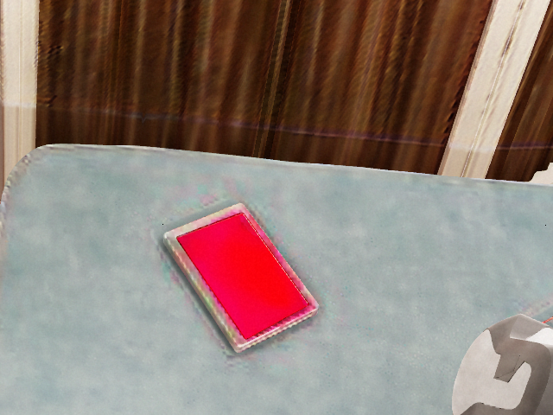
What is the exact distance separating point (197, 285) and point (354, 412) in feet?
0.58

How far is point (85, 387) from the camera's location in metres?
1.66

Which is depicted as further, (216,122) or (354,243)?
(216,122)

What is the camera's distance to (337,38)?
2.04 meters

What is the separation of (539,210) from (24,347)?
48.7 cm

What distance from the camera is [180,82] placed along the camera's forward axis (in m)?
2.13

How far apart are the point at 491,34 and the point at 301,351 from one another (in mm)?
465

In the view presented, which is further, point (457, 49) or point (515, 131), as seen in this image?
point (515, 131)

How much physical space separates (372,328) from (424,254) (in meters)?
0.09

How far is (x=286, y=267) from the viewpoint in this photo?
1.73m

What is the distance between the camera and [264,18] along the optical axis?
202.7 cm

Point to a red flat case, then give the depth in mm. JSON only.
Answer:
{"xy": [253, 291], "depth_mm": 1715}

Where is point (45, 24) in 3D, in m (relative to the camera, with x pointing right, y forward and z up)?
(-0.242, 2.061, 0.191)

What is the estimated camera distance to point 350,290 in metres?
1.74

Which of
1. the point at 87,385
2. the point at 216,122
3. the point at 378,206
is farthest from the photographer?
the point at 216,122

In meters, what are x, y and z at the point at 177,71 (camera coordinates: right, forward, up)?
(-0.106, 2.116, 0.146)

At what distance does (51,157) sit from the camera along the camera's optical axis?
5.844 ft

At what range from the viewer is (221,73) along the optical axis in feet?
6.91
